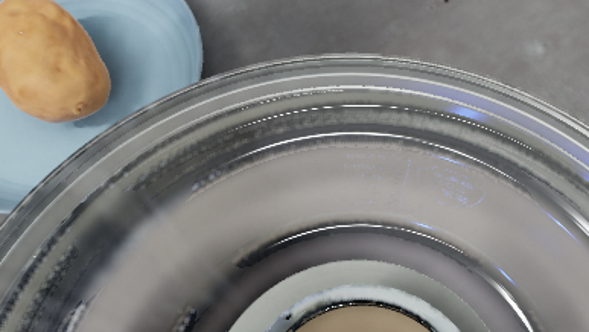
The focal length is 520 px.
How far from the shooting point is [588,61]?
35.0 cm

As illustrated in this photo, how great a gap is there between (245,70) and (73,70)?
185 mm

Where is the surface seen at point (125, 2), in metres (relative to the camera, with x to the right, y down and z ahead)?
(-0.122, -0.119, 0.402)

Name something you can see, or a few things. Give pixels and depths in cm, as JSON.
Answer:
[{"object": "potato", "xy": [31, 67], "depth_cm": 31.8}]

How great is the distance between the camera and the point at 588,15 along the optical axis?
1.205ft

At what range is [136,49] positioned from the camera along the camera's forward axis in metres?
0.385

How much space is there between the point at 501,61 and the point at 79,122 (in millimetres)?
290

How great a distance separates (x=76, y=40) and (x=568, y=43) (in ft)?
1.076

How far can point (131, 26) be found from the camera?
0.395 m

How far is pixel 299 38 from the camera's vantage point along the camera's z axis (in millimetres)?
382

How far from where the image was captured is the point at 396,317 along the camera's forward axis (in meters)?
0.090

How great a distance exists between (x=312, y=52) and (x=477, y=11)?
126 millimetres

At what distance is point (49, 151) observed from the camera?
1.160 feet

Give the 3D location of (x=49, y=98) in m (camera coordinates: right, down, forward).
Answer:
(-0.142, -0.039, 0.322)

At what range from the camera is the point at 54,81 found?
1.049 feet
